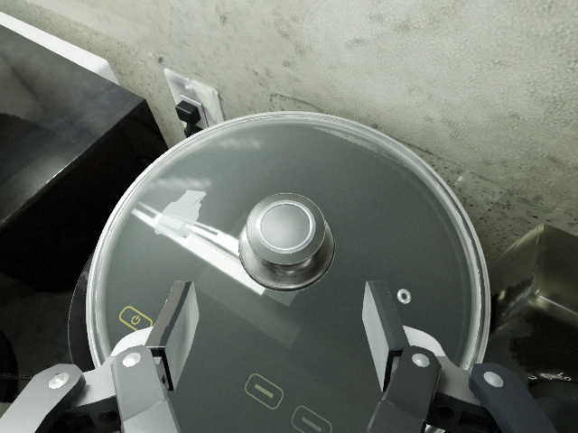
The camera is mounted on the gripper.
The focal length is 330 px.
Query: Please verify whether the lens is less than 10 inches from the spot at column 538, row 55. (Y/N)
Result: Y
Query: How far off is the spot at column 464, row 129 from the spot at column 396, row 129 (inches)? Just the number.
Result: 2.1
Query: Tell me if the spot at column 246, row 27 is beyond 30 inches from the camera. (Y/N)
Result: N
